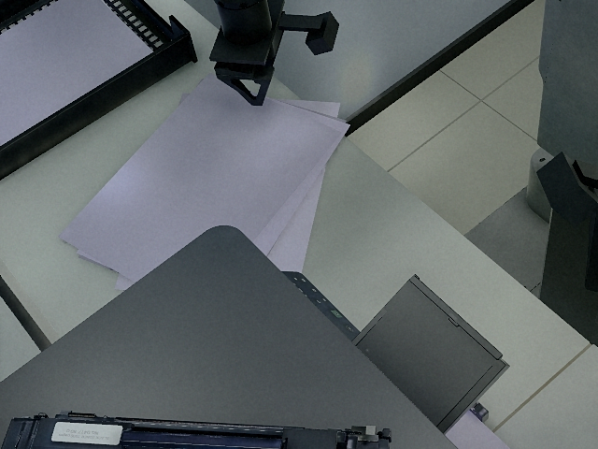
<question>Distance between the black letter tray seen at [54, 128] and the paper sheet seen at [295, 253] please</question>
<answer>about 14.1 in</answer>
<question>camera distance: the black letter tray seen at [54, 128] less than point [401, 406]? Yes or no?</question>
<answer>no</answer>
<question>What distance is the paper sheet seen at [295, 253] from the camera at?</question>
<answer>about 42.2 in</answer>
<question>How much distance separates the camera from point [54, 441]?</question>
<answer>about 25.0 in</answer>
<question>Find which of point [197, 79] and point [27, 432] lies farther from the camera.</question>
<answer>point [197, 79]</answer>
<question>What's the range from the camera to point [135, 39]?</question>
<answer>about 51.0 in</answer>
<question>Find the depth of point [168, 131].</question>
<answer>about 47.0 in</answer>
